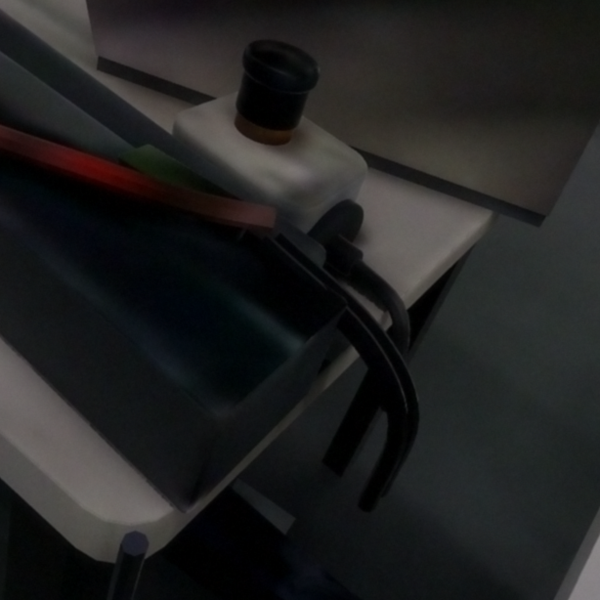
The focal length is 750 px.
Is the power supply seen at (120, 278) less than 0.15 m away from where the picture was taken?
no
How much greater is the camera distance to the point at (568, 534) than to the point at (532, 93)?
0.863 m
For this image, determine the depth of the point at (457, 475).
1.260 m
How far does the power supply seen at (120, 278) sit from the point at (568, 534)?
1.182 m
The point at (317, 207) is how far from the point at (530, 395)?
1.250 m
